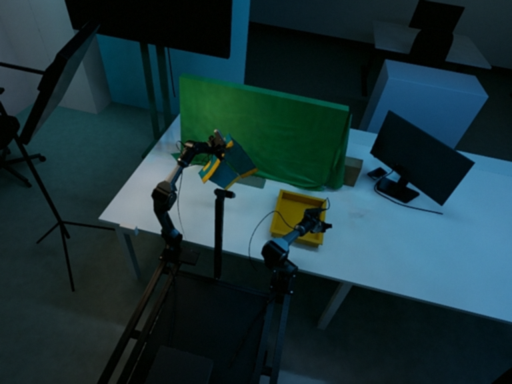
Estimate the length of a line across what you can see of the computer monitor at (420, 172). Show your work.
Real size ≈ 60.2 cm
Edges: (373, 144), (452, 192)
Size in the image = √((452 - 373)² + (192 - 144)²) = 92 px
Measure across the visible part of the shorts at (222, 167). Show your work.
Real size ≈ 29.5 cm
Edges: (202, 182), (245, 151)
Size in the image = √((245 - 202)² + (182 - 151)²) = 53 px
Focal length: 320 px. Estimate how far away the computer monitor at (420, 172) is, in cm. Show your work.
Depth = focal length × real size / size in the image = 320 × 60.2 / 92 = 209.4 cm
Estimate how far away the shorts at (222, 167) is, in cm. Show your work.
Depth = focal length × real size / size in the image = 320 × 29.5 / 53 = 178.1 cm
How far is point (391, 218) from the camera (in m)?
2.028
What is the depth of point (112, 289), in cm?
228.8
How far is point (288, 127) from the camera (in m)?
1.877
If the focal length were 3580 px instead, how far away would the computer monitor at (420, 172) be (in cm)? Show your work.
Depth = focal length × real size / size in the image = 3580 × 60.2 / 92 = 2342.6 cm
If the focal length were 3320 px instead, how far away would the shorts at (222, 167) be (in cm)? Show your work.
Depth = focal length × real size / size in the image = 3320 × 29.5 / 53 = 1847.9 cm
